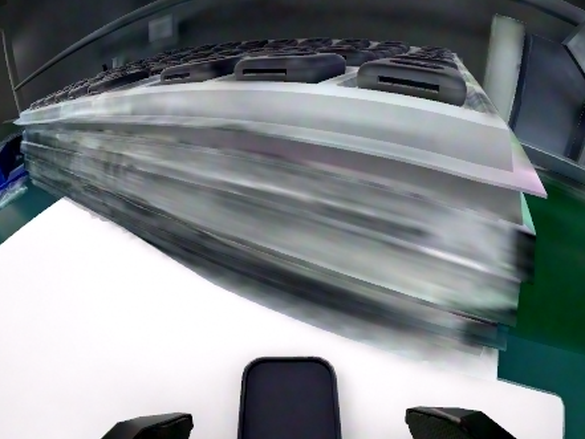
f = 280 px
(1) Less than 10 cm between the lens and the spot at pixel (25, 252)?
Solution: nope
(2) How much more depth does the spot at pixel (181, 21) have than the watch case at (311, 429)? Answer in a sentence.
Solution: The range offset of the spot at pixel (181, 21) beyond the watch case at (311, 429) is 41.8 cm.
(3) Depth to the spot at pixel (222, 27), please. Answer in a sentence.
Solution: Along the camera's viewing axis, the spot at pixel (222, 27) is 48.0 cm out.
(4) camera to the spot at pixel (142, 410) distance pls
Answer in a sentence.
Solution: The distance between the lens and the spot at pixel (142, 410) is 9.7 cm.
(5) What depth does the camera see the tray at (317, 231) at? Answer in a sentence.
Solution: In this image, the depth of the tray at (317, 231) is roughly 9.9 cm.
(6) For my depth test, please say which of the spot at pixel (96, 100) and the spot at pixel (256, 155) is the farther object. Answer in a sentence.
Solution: In this photo, of the spot at pixel (96, 100) and the spot at pixel (256, 155), the more distant one is the spot at pixel (96, 100).
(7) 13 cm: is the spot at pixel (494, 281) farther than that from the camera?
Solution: nope
